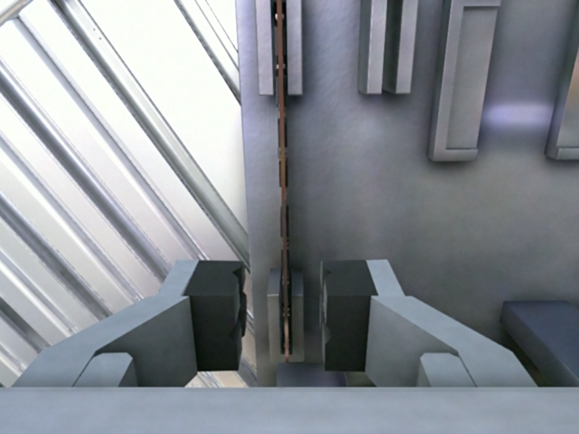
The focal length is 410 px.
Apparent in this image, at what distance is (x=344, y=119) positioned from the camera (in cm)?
15.9

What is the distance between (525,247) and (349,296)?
0.460ft

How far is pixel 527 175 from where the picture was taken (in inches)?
6.58

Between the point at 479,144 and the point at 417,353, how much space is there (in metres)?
0.12

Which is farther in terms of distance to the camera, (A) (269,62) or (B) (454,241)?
(B) (454,241)

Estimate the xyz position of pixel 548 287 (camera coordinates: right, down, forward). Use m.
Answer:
(0.120, 0.033, 0.187)

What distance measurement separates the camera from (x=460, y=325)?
0.07 meters

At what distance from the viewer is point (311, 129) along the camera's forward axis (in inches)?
6.33

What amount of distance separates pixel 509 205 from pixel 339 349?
129 mm

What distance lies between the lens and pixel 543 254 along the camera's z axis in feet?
0.59

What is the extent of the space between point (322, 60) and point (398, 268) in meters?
0.10

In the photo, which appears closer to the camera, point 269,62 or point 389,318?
point 389,318

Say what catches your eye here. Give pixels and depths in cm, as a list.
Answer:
- ram (286, 285): 15.3 cm

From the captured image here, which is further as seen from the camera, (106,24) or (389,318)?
(106,24)

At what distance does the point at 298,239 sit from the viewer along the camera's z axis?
0.18 m

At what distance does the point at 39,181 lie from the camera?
182 millimetres

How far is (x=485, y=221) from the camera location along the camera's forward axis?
175mm

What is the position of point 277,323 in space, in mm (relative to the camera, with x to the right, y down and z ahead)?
(-5, 44, 168)
